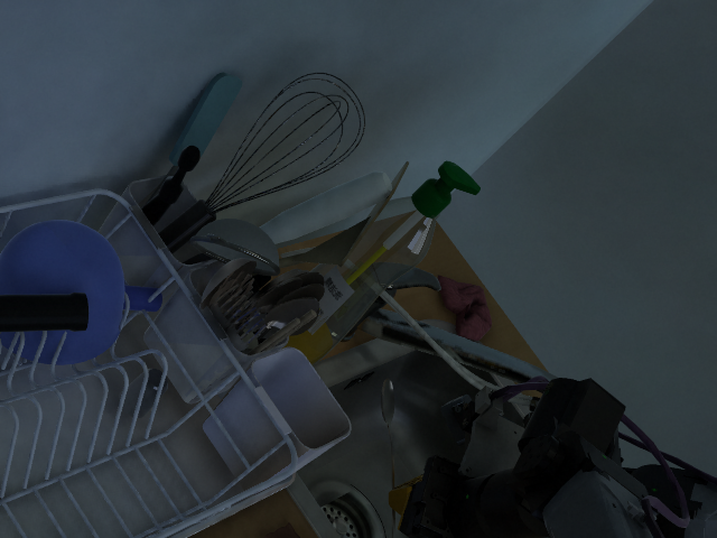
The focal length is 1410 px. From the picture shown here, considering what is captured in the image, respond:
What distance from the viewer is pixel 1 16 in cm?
93.4

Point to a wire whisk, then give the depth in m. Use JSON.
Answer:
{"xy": [195, 216], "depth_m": 1.306}

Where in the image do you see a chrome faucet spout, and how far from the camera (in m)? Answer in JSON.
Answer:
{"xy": [397, 328], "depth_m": 1.515}

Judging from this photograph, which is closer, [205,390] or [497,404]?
[497,404]

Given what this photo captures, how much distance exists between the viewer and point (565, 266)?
2.125 metres

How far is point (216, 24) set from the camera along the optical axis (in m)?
1.151

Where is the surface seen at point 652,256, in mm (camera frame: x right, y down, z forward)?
(425, -19, 2043)

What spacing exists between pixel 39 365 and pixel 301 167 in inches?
18.74

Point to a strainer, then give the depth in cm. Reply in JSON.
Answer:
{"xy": [240, 241], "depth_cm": 118.4}

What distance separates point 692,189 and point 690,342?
0.727 feet

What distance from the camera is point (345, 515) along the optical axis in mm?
1646

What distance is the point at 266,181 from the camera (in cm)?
157.9

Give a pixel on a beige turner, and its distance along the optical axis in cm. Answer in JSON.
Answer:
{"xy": [341, 248], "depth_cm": 125.4}

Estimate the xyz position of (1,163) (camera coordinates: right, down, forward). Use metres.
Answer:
(-0.283, -0.084, 1.122)

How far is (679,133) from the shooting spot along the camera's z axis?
1986 mm

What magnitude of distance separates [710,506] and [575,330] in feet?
2.874

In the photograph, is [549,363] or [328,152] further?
[549,363]

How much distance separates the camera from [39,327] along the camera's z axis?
1.127 m

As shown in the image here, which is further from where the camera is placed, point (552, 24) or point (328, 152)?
point (552, 24)

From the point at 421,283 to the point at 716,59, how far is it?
26.09 inches

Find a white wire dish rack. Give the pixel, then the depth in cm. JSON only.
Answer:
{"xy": [183, 286], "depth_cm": 125.1}

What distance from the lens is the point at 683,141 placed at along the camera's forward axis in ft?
6.510
